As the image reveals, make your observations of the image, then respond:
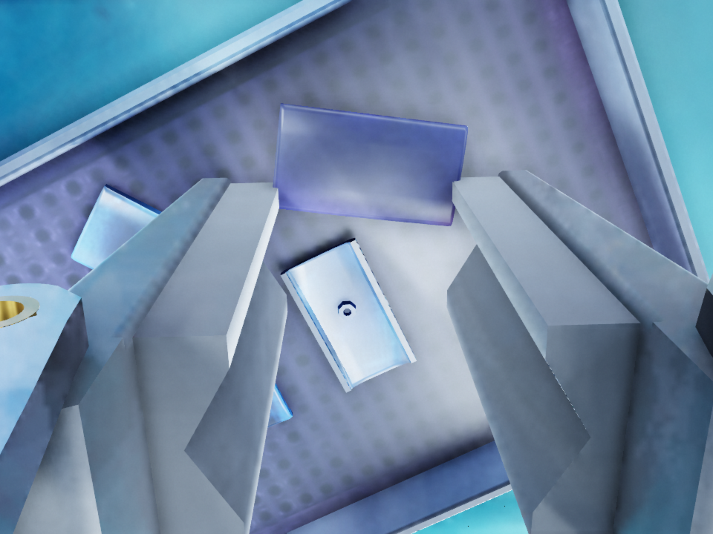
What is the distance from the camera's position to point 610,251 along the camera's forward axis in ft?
0.231

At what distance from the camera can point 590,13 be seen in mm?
112

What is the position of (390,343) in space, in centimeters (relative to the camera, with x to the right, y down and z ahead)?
(0.7, 1.5, 13.6)

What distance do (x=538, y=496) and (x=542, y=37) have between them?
8.4 cm

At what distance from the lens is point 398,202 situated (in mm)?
104

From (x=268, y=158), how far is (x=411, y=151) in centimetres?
3.2

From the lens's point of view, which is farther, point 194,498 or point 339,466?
point 339,466

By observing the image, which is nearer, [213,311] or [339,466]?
[213,311]

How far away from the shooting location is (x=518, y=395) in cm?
7.5

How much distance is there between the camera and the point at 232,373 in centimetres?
7.7

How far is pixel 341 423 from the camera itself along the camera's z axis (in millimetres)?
143

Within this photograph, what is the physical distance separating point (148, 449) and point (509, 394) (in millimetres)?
39

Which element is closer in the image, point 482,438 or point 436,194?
point 436,194

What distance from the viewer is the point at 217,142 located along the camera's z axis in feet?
0.401

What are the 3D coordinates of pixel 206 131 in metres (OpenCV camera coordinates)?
(-0.026, -0.024, 0.121)

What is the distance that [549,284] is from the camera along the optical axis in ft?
0.212

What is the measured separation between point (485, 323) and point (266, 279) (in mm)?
35
